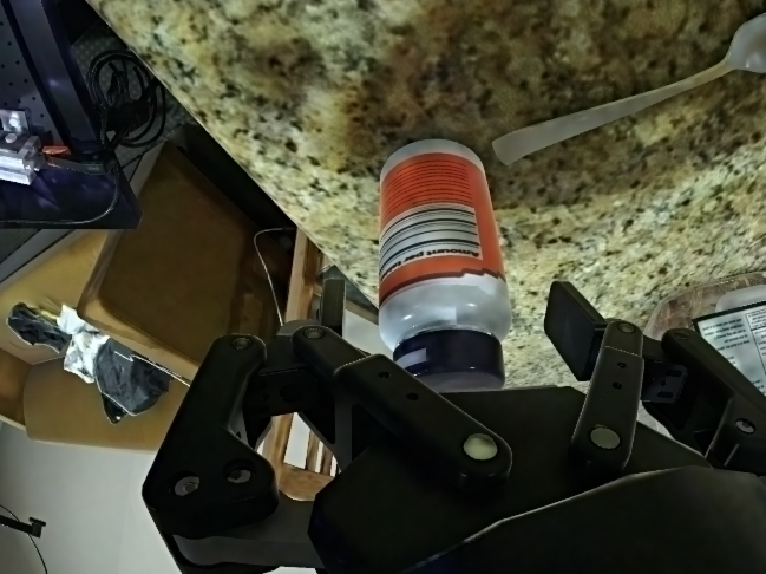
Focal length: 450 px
In the wrist camera view, aligning the jaws with the surface at <182, 44> takes a move of 10.4 cm left and 9.8 cm up.
To be level with the surface at <182, 44>, the gripper must still advance 1.8 cm.
Seen from the wrist camera, the surface at <751, 160> is offset from the fingertips by 18.4 cm right.
In the photo, the surface at <606, 31> is found to the right of the gripper.
The gripper's vertical error to the surface at <606, 31>, expressed in its own frame, is 10.5 cm up.
In the gripper's camera frame, the direction toward the surface at <751, 160> is up.
The along-axis distance from the fingertips to the surface at <606, 31> works out to 0.7 cm.
